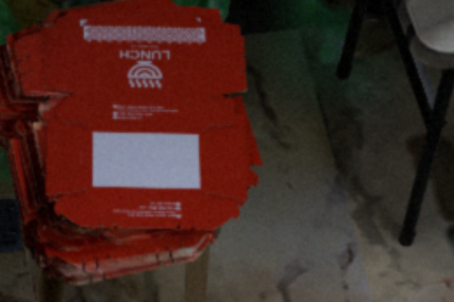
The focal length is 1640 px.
the flattened box near x=149, y=140 broader than 0.1 m
(Y/N) Y
